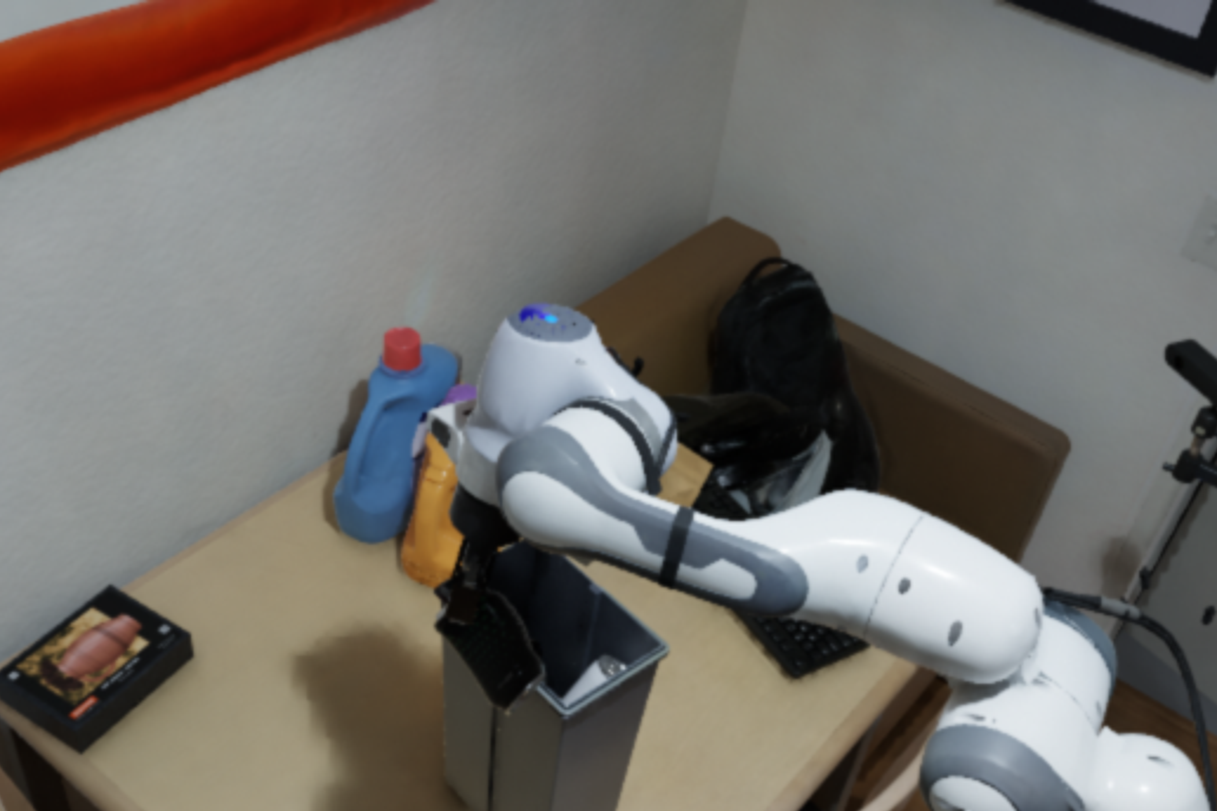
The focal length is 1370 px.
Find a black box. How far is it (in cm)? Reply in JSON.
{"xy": [95, 647], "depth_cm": 174.8}
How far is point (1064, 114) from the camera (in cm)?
221.3
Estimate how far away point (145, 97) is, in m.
1.529
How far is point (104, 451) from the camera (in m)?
1.765
